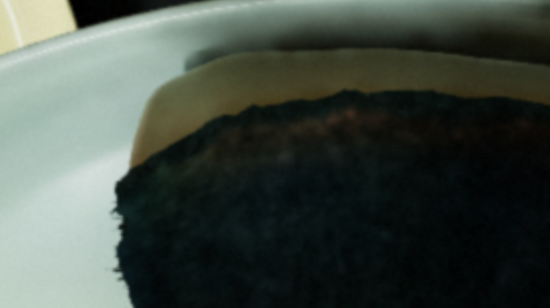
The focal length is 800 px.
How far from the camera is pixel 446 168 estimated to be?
0.191ft

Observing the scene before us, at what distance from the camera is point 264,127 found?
0.187 feet

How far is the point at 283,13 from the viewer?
6.1cm

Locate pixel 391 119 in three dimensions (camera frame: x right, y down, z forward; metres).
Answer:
(0.009, -0.002, 0.058)

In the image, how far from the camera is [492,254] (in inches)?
2.30

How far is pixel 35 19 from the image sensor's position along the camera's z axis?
0.193 meters

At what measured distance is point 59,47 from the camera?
6.3 centimetres

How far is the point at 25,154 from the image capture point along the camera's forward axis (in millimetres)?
90

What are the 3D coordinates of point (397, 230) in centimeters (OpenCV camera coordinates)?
(0.9, 0.6, 5.9)

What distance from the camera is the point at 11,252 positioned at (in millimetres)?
97

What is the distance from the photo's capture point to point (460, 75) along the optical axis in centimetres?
6.7
